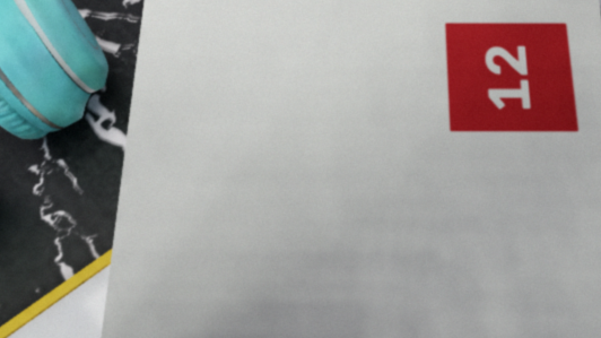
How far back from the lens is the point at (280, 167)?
2.5 in
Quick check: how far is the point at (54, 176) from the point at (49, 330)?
3.2 in
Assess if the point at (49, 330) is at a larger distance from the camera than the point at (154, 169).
Yes
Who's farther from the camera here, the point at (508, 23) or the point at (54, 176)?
The point at (54, 176)
